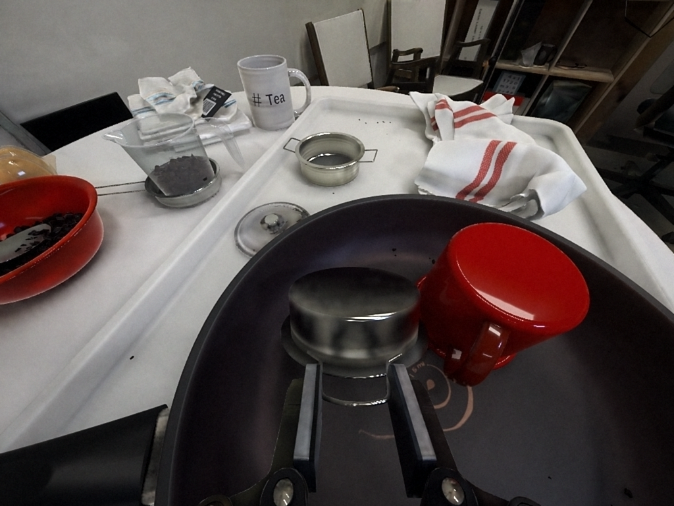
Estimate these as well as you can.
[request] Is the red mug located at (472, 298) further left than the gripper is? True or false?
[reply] false
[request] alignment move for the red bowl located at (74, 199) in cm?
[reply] left 31.9 centimeters / up 5.1 centimeters
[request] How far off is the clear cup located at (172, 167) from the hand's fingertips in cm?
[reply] 29.8 centimeters
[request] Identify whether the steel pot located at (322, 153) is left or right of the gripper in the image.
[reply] left
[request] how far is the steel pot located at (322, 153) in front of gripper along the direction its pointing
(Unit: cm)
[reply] 32.5 centimeters
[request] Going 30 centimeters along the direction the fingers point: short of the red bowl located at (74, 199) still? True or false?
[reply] false
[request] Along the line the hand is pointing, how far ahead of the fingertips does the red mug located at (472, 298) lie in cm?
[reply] 3.3 centimeters
